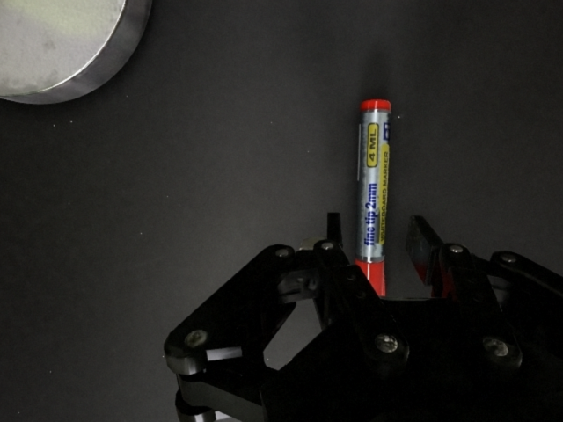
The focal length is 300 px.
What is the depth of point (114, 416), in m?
0.214
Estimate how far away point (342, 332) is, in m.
0.085
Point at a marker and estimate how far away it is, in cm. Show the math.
Pixel: (369, 248)
Opposite edges: (370, 262), (375, 99)
Apparent size = √((375 - 370)² + (262 - 99)²) = 163 px
Real size ≈ 9.3 cm
Distance from the camera = focal length · real size / apparent size = 300 · 9.3 / 163 = 17.1 cm
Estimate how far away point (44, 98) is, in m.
0.176
